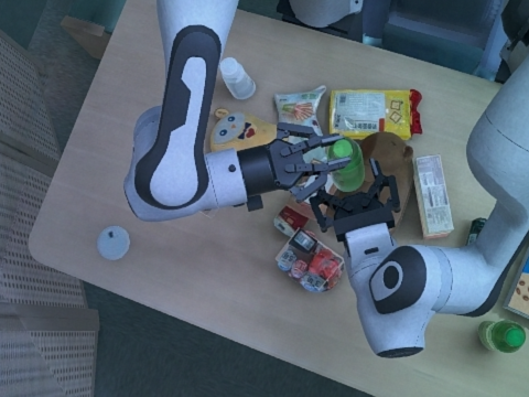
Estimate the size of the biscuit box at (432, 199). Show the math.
Real size ≈ 16.3 cm
Endpoints: (425, 155), (439, 236)
Apparent size = sqrt((439 - 425)^2 + (236 - 155)^2) = 82 px
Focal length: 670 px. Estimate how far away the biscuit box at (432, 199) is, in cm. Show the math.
Depth = focal length * real size / apparent size = 670 * 16.3 / 82 = 133.2 cm
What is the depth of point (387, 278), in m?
0.933
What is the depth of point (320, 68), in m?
1.472
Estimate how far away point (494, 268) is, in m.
0.941
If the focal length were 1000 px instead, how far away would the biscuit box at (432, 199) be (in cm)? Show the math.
Depth = focal length * real size / apparent size = 1000 * 16.3 / 82 = 198.8 cm
